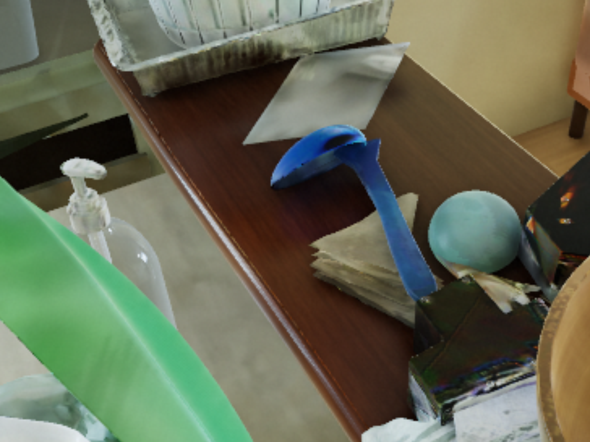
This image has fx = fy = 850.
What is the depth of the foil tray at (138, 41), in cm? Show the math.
Real size ≈ 28.4 cm
Edge pixels: (113, 66), (390, 15)
Size in pixels = sqrt((390 - 113)^2 + (66 - 15)^2) = 282 px
Distance = focal length * real size / size in pixels = 850 * 28.4 / 282 = 85.6 cm
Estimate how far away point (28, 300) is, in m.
0.256
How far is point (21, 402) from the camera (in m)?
0.493
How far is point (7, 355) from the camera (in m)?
0.835
